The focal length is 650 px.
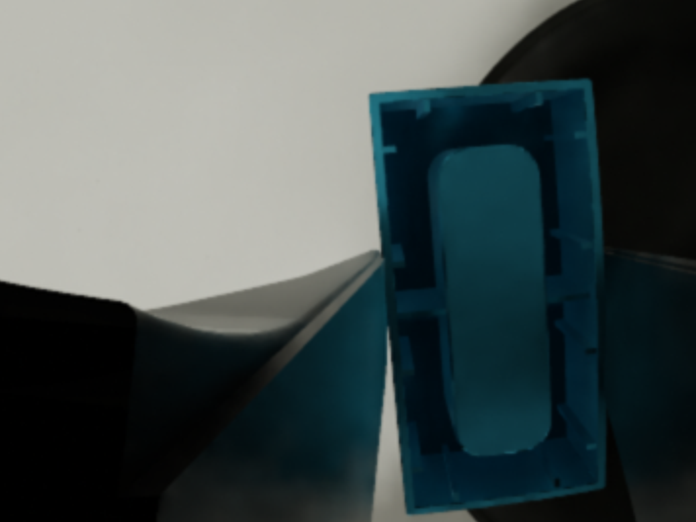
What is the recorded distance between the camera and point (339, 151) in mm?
210

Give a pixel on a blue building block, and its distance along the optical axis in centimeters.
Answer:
[448, 173], 8.8 centimeters

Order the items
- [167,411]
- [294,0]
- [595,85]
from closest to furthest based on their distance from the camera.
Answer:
[167,411], [595,85], [294,0]

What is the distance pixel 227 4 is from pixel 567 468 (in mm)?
185

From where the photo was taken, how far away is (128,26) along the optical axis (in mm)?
218

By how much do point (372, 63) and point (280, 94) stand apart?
0.107ft

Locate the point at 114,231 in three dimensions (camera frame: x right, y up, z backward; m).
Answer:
(-0.083, 0.009, -0.221)

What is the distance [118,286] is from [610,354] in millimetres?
180

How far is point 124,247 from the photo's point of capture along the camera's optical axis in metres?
0.221

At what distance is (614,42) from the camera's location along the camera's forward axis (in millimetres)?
164

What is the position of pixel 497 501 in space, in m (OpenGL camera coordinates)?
(0.022, -0.038, -0.094)

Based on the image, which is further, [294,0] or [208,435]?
[294,0]

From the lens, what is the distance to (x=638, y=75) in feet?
0.589

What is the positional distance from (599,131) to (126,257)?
0.165 m

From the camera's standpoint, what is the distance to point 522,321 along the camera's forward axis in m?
0.091

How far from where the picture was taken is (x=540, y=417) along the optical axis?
93 millimetres

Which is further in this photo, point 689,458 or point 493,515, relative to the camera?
point 493,515

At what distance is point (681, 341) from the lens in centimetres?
6.4
